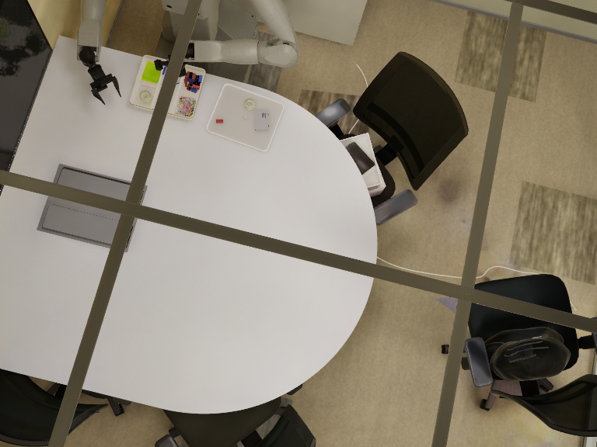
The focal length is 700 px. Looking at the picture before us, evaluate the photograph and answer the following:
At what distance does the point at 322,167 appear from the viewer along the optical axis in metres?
3.23

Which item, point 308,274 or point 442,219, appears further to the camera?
point 442,219

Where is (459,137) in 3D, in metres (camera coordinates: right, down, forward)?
(0.692, -0.371, 3.039)

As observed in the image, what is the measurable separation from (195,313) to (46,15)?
1.45 m

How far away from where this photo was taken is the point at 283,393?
2970 millimetres

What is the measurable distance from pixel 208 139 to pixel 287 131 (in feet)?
1.19

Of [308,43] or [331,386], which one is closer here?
[331,386]

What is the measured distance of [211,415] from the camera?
319.3 centimetres

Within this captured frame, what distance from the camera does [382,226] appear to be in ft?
12.87

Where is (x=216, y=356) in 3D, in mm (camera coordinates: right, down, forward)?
(-347, 564, 2983)

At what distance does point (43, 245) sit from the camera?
3.03 m

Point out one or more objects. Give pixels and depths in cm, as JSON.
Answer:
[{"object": "bag", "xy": [517, 350], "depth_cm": 303.0}, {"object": "shallow rectangular tray", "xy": [235, 120], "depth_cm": 323.8}, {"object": "white container", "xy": [373, 178], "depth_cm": 341.4}]

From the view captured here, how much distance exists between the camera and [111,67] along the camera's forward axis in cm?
325.3

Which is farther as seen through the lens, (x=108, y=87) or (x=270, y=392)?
(x=108, y=87)

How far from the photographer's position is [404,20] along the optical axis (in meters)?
4.24

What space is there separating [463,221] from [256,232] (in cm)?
140.0

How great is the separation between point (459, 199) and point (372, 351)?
100.4 cm

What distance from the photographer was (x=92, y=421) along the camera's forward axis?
11.645 ft
